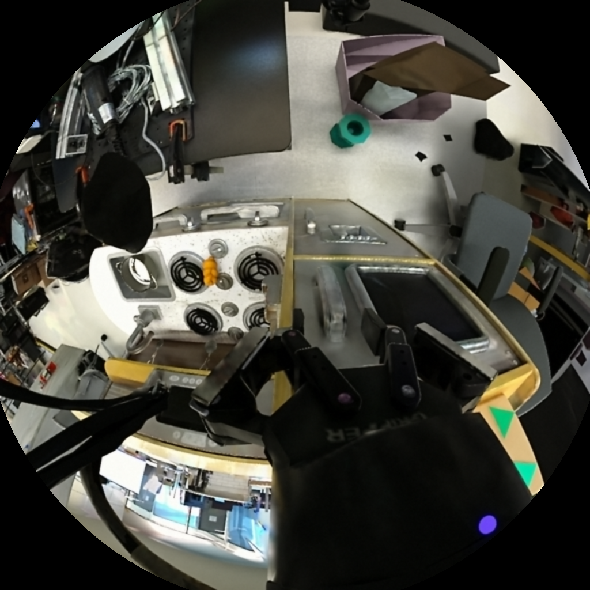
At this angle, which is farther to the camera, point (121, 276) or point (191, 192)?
point (191, 192)

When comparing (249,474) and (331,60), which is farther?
(331,60)

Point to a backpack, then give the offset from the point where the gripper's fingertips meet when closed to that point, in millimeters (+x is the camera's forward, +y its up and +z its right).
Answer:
(79, 231), offset (608, 394, -1304)

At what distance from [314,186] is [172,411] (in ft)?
3.307

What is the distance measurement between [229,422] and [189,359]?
2.188ft

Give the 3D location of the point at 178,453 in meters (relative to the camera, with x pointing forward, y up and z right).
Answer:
(0.271, -0.280, -0.207)

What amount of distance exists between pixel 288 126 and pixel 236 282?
16.06 inches

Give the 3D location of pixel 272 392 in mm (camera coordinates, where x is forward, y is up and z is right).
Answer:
(382, -185, -43)

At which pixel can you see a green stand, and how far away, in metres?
[356,129], 0.657 metres

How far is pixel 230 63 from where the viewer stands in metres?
0.185

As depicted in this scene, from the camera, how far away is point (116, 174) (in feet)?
0.090

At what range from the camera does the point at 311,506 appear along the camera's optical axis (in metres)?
0.028

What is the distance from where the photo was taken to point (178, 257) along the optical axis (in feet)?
1.696

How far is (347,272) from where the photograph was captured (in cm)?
28.2

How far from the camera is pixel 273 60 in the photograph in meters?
0.189

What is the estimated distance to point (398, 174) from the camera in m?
0.874

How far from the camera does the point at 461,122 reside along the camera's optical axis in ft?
2.134

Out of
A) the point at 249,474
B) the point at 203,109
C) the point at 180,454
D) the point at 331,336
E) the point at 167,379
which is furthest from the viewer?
the point at 167,379

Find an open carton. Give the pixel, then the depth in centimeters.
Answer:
(419, 85), 28.3 centimeters

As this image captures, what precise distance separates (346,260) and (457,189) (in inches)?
44.78
